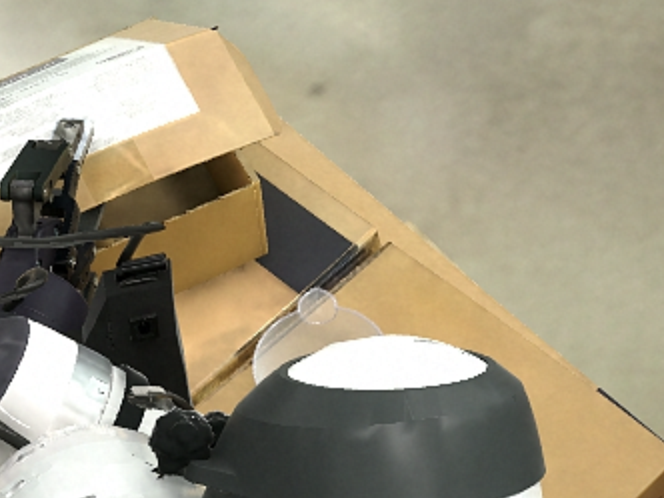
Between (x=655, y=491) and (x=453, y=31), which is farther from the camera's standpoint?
(x=453, y=31)

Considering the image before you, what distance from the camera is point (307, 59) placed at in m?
2.775

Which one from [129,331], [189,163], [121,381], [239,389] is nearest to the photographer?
[121,381]

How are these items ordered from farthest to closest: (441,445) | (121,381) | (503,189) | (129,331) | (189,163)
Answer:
(503,189) > (189,163) > (129,331) > (121,381) > (441,445)

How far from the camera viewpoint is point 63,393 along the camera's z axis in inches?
48.00

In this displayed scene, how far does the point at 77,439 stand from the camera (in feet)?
3.311

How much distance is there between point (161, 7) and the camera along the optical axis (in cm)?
283.8

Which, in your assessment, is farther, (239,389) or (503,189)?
(503,189)

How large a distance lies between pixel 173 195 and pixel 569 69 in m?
1.087

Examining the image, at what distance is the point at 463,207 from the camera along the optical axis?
2632 millimetres

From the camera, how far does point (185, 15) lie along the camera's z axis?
282.8 centimetres

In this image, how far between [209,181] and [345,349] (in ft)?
2.784

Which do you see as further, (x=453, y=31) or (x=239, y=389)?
(x=453, y=31)

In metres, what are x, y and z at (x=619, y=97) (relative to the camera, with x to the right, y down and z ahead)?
(0.296, -0.157, 2.710)

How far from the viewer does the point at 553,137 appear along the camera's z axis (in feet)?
8.800

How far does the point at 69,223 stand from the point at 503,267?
1189mm

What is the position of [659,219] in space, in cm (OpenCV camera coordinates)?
(32.4, -3.0, 260.5)

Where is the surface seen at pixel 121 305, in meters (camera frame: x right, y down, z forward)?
(-0.107, 0.028, 1.326)

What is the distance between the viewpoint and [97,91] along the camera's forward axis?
1.537 m

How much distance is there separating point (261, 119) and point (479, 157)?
115.2 cm

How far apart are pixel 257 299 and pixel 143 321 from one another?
343mm

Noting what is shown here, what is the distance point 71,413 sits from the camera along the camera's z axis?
1.218 metres

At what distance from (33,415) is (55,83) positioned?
38.4 cm
